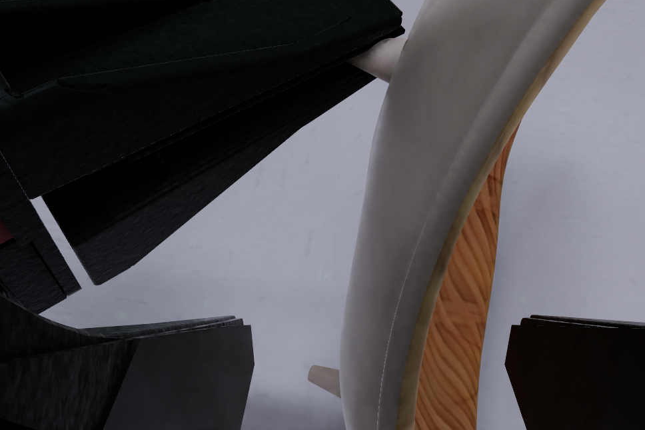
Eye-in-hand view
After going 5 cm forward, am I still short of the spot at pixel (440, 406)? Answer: yes
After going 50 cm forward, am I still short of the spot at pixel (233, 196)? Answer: no
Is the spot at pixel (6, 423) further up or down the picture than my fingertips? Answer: down
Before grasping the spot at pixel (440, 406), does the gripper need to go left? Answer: no
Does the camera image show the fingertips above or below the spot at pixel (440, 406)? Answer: above
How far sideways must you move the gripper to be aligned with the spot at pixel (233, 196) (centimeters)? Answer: left 5.8 cm
